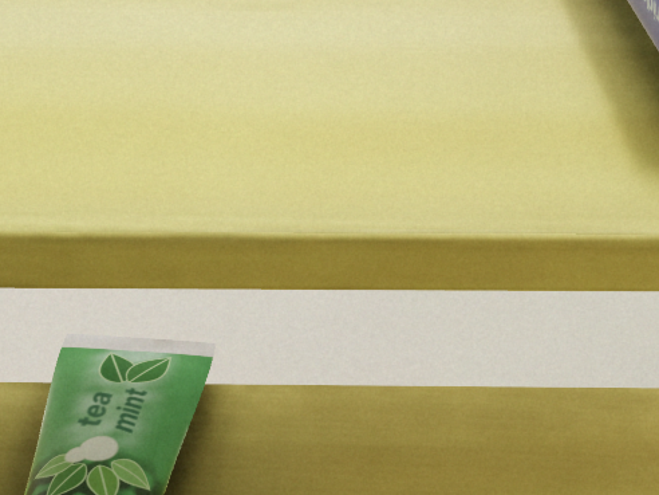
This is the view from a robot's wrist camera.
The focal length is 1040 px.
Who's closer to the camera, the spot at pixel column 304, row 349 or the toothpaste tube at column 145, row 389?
the toothpaste tube at column 145, row 389
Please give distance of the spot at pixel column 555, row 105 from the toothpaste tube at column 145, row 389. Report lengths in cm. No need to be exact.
20 cm
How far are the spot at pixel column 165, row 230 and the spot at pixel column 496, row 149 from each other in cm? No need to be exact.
4 cm
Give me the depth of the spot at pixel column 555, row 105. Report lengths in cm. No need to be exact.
13 cm
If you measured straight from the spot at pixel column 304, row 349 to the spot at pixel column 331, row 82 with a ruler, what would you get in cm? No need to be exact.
30 cm
